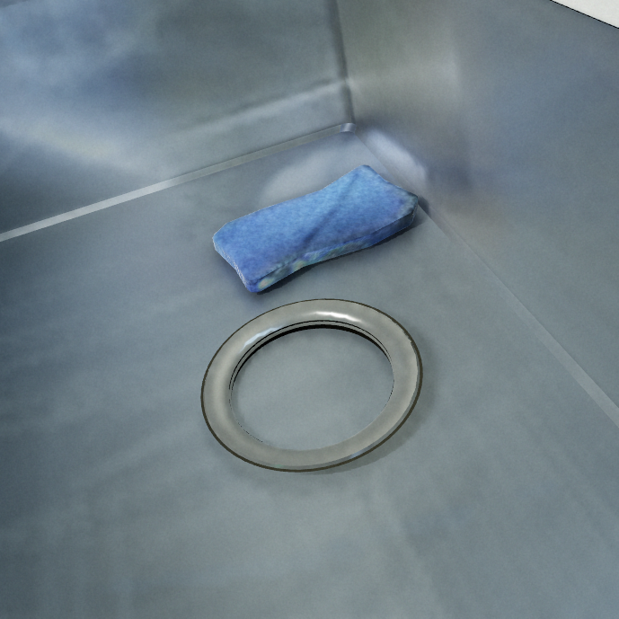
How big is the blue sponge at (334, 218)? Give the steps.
Real size ≈ 13.0 cm
Endpoints: (229, 264), (404, 188)
Apparent size = √((404 - 229)² + (264 - 188)²) = 191 px
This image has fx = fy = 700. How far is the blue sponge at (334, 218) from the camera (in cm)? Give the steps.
Depth = focal length × real size / apparent size = 700 × 13.0 / 191 = 47.6 cm
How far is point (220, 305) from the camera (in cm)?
44.1
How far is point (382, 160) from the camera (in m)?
0.536
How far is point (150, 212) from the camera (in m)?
0.551
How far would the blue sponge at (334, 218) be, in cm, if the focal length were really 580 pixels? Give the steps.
Depth = focal length × real size / apparent size = 580 × 13.0 / 191 = 39.5 cm
